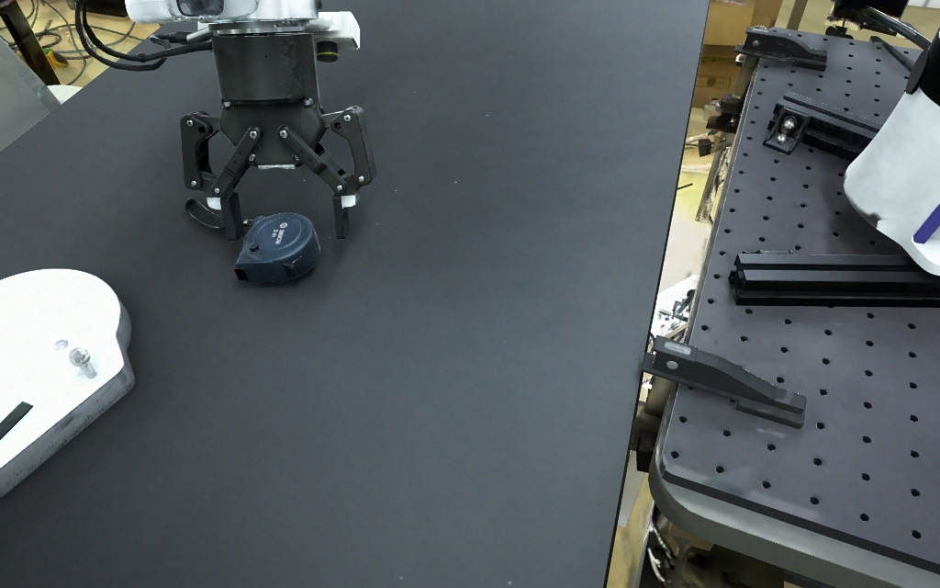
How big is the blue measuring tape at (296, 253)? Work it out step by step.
Real size ≈ 6.3 cm
Opposite edges: (242, 249), (319, 245)
Size in pixels = √((319 − 242)² + (249 − 245)²) = 77 px
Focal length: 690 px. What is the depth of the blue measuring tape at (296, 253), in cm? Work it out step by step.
Depth = focal length × real size / size in pixels = 690 × 6.3 / 77 = 56.5 cm
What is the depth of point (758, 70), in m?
0.797
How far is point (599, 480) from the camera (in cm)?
46.0
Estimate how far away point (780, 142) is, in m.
0.703
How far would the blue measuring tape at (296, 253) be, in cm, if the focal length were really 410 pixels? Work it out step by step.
Depth = focal length × real size / size in pixels = 410 × 6.3 / 77 = 33.5 cm
